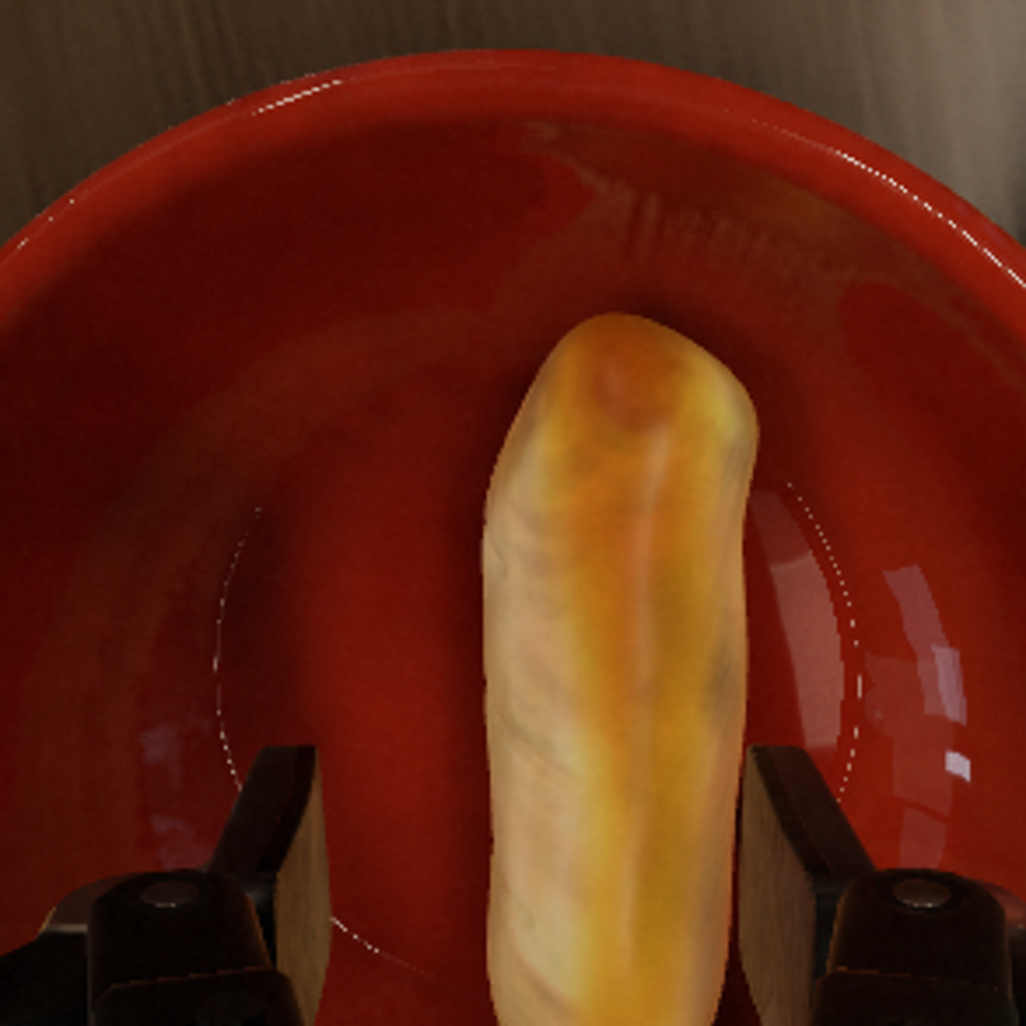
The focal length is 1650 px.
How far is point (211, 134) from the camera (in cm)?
17.3
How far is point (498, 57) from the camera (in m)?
0.170
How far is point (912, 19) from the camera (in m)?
0.219
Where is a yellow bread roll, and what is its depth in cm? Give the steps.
Position in the image: (579, 477)
Opposite edges: (483, 665), (745, 677)
Span in pixels = sqrt((745 - 483)**2 + (677 - 665)**2) = 262 px
Actual span ~ 3.2 cm
Depth = focal length * actual span / span in pixels = 1650 * 3.2 / 262 = 20.2 cm
